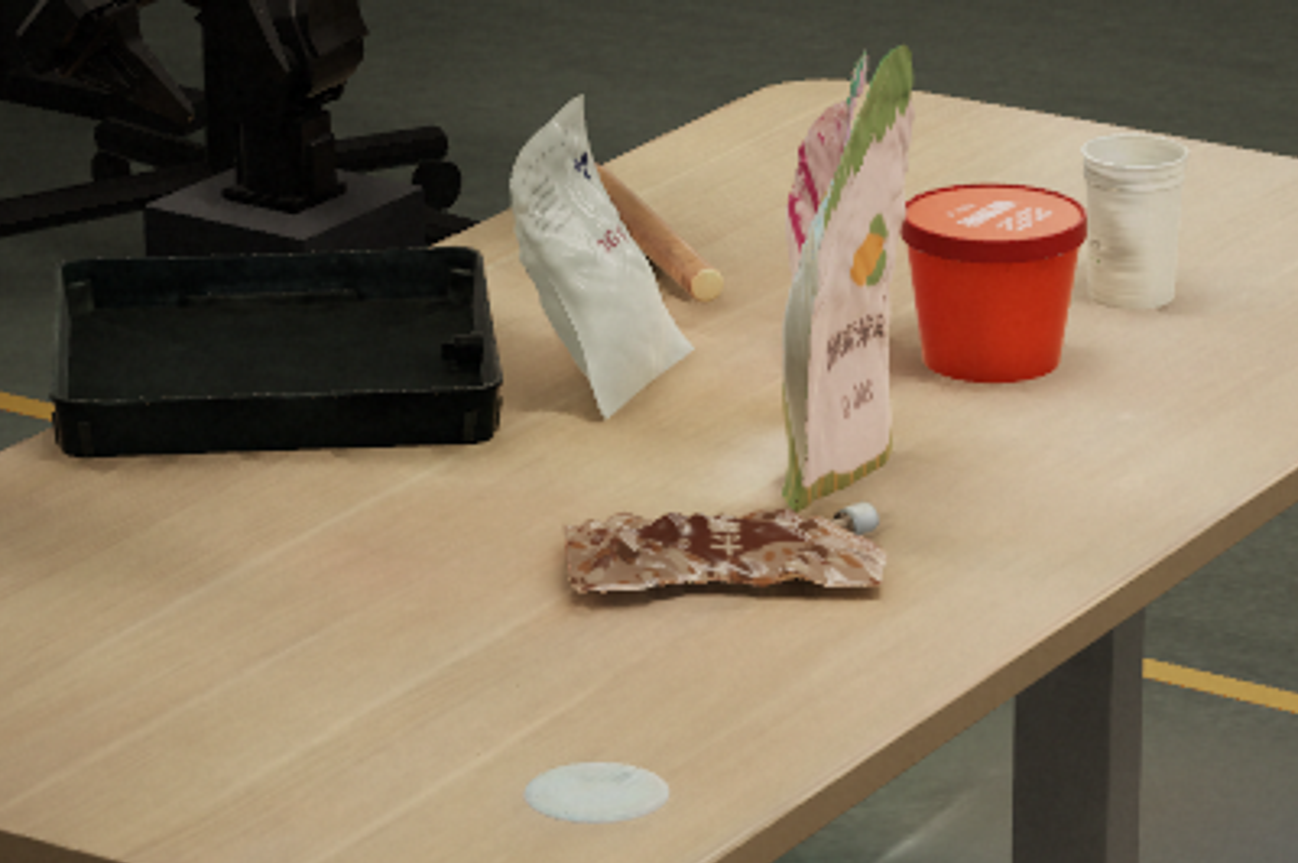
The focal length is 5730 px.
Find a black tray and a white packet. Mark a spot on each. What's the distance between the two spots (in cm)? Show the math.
Black tray: at (219, 322), depth ≈ 374.4 cm
White packet: at (579, 264), depth ≈ 357.8 cm
Gap across the image ≈ 24.3 cm
Depth gap = 374.4 - 357.8 = 16.6 cm
Total distance = sqrt(gap across the image^2 + depth gap^2) = sqrt(24.3^2 + 16.6^2) = 29.4 cm
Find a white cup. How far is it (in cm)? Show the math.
Position in the image: (1147, 186)
Edge pixels: (1134, 133), (1134, 308)
Span in pixels = 308 - 133 = 175 px
True span ≈ 11.9 cm
Distance = focal length * true span / span in pixels = 5730 * 11.9 / 175 = 389.6 cm
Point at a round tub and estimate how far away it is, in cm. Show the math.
Position in the image: (1027, 326)
Edge pixels: (915, 312), (1067, 315)
Span in pixels = sqrt((1067 - 915)^2 + (315 - 312)^2) = 152 px
True span ≈ 9.7 cm
Distance = focal length * true span / span in pixels = 5730 * 9.7 / 152 = 365.7 cm
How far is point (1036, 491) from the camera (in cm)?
346.9
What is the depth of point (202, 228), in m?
3.972
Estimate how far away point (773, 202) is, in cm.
399.5
